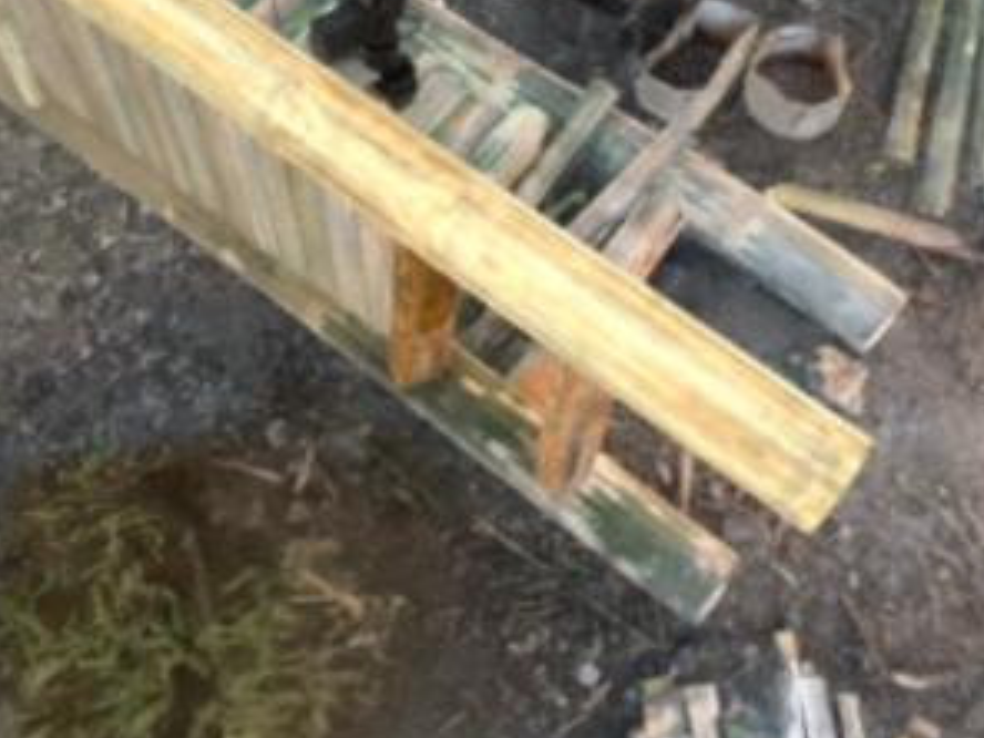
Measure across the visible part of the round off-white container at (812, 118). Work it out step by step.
Actual span ≈ 17.0 cm
Edges: (745, 100), (848, 79)
Apparent span = √((848 - 745)² + (100 - 79)²) = 105 px
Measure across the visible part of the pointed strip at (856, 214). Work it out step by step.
Actual span ≈ 33.4 cm
Edges: (761, 188), (963, 245)
Apparent span = √((963 - 761)² + (245 - 188)²) = 210 px
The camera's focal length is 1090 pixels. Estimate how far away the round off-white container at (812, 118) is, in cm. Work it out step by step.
Depth = focal length · actual span / apparent span = 1090 · 17.0 / 105 = 176.5 cm
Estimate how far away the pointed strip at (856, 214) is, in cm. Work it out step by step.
Depth = focal length · actual span / apparent span = 1090 · 33.4 / 210 = 173.4 cm
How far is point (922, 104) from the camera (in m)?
1.87
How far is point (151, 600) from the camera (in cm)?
144.8
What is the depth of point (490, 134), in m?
1.75
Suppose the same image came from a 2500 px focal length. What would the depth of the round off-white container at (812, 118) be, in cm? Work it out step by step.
Depth = focal length · actual span / apparent span = 2500 · 17.0 / 105 = 404.8 cm
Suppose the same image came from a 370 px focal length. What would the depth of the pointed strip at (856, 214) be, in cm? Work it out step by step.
Depth = focal length · actual span / apparent span = 370 · 33.4 / 210 = 58.8 cm
